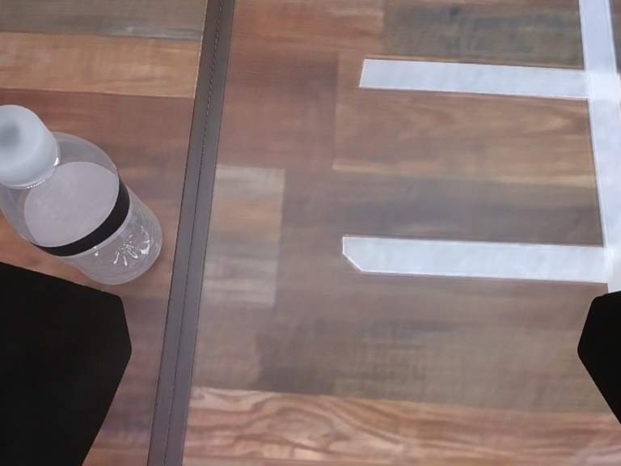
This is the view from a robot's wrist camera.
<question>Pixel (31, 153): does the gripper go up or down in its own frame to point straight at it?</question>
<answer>down</answer>
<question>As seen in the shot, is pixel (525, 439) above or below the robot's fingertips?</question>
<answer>below</answer>
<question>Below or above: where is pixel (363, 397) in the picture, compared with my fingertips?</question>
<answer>below</answer>
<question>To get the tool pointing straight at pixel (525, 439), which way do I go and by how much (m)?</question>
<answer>0.130 m right, then 0.231 m down</answer>
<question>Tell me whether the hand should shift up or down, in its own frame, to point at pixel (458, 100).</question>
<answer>down</answer>
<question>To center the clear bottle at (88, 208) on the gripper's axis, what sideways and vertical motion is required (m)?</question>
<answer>0.119 m left, then 0.069 m down</answer>
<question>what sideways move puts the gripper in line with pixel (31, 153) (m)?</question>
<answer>0.126 m left</answer>
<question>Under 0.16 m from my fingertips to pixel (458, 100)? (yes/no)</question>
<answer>no</answer>
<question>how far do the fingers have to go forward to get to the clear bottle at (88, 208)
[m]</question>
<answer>0.175 m</answer>
